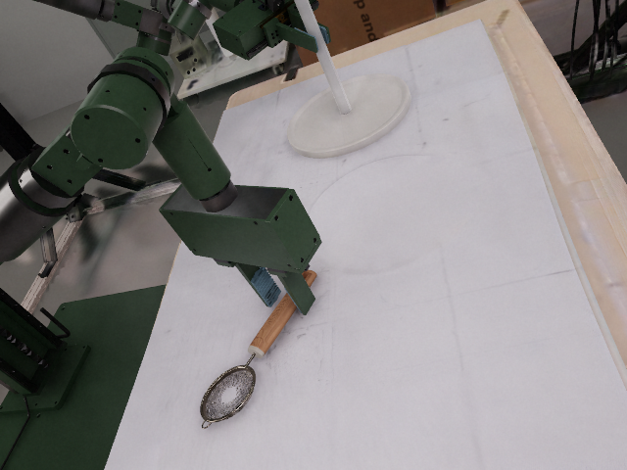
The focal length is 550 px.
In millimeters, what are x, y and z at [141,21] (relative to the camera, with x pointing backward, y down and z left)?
(-1190, -466, 374)

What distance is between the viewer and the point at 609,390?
43.0 centimetres

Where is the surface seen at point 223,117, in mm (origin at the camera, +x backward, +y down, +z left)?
(-1075, -230, 176)

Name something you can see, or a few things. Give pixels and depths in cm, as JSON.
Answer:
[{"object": "wooden handled mesh strainer", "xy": [262, 347], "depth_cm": 58.2}, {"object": "white stand", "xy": [366, 111], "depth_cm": 85.6}]

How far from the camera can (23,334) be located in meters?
1.260

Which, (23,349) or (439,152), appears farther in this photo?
(23,349)

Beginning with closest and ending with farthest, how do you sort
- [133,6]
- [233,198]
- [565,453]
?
[565,453], [233,198], [133,6]

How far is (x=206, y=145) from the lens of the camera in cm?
47.8

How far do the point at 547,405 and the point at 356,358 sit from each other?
18.0 centimetres

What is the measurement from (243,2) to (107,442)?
879 mm

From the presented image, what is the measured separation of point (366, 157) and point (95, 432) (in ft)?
2.705

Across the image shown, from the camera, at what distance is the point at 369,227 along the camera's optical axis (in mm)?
676

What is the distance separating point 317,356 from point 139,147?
29.0cm

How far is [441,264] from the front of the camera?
58.9cm

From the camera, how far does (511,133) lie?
69.9 centimetres

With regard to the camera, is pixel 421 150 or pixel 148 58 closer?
pixel 148 58

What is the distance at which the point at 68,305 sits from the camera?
1.521 m

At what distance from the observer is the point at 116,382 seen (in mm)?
1223
